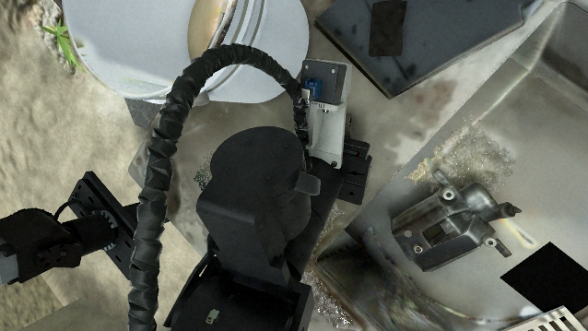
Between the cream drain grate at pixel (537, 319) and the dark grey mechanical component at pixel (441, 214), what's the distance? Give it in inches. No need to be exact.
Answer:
9 in
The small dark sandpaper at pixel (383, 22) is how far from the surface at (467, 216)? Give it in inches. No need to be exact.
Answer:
12 in
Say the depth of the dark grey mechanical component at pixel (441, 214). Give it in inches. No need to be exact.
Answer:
16 in
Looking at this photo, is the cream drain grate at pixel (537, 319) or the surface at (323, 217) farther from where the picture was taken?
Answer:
The cream drain grate at pixel (537, 319)
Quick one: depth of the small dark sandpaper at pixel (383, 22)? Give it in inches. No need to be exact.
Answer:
12 in
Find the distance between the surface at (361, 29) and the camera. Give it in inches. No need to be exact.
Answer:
13 in
